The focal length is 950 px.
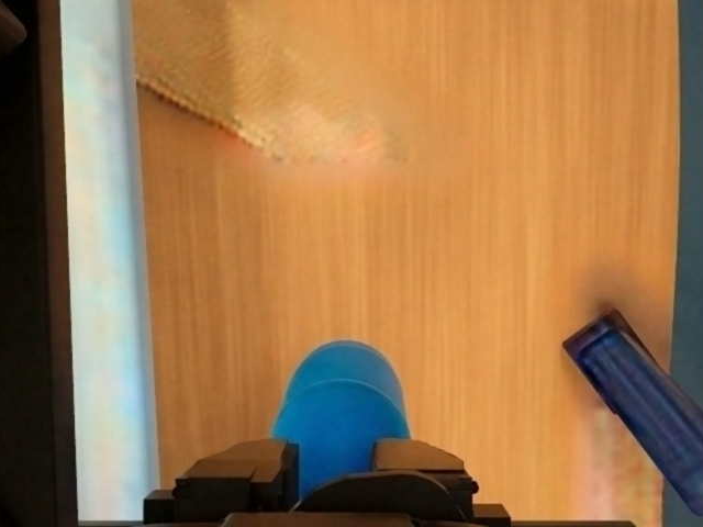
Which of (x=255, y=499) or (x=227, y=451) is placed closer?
(x=255, y=499)

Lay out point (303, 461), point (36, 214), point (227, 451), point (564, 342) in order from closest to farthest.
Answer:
point (36, 214)
point (227, 451)
point (303, 461)
point (564, 342)

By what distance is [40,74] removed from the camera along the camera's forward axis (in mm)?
31

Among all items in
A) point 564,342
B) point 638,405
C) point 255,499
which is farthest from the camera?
point 564,342

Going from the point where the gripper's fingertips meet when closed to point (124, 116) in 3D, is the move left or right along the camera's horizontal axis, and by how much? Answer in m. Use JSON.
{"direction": "left", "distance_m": 0.054}

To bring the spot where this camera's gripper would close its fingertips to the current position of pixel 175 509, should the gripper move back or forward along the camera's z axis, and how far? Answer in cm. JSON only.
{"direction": "back", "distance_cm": 5.0}

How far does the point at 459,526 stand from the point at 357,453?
0.223 feet

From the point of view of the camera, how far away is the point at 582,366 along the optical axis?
321 mm

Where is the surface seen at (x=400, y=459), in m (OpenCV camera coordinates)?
(0.008, 0.033, 0.158)

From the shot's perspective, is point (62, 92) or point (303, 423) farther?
point (303, 423)

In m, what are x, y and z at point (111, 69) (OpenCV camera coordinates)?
(-0.060, -0.048, 0.237)

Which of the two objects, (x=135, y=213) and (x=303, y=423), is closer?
(x=303, y=423)

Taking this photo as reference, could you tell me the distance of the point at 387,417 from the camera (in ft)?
0.69

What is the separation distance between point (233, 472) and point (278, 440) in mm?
40

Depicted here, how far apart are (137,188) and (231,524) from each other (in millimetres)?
142

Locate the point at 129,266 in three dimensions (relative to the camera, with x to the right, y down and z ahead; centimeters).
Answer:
(-5.8, 0.1, 24.6)

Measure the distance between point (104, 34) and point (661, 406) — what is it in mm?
205

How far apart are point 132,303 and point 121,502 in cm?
5.5

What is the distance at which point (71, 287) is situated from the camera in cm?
24.7

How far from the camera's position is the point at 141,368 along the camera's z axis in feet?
0.82

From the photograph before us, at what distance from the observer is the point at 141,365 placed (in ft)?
0.82

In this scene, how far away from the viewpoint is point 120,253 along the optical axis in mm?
245

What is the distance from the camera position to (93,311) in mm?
248

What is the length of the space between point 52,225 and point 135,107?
225mm

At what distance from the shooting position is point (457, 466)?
151 millimetres

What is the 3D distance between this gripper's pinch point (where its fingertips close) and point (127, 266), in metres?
0.09

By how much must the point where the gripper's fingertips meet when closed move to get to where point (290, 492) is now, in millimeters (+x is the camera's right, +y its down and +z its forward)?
(-7, -8, -31)
